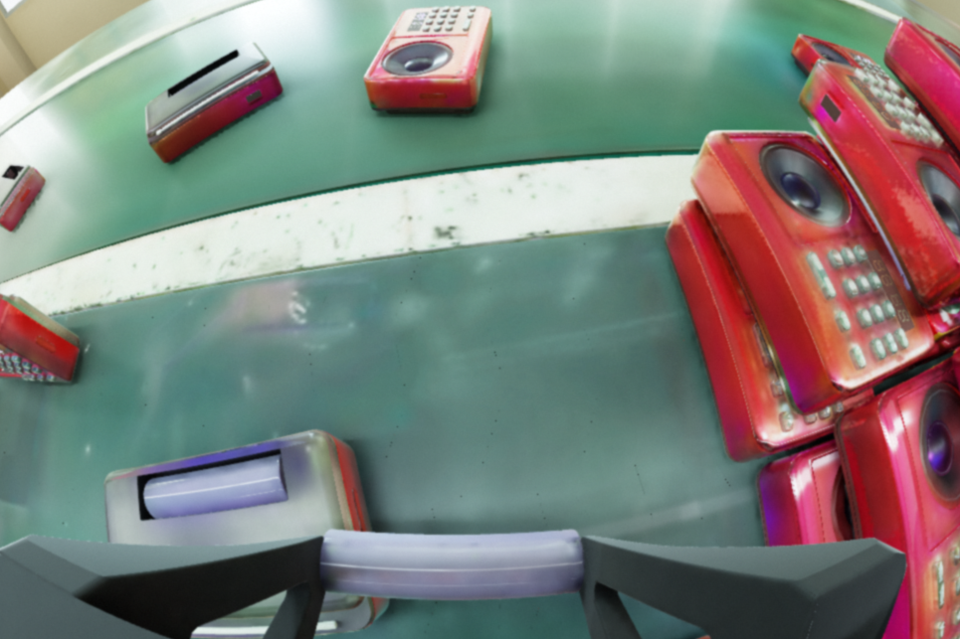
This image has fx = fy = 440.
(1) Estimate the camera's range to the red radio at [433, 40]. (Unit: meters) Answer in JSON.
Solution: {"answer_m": 0.26}
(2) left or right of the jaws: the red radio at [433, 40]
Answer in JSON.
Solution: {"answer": "left"}
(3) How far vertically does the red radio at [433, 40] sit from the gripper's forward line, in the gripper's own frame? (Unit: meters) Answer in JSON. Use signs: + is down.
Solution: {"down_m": -0.25}
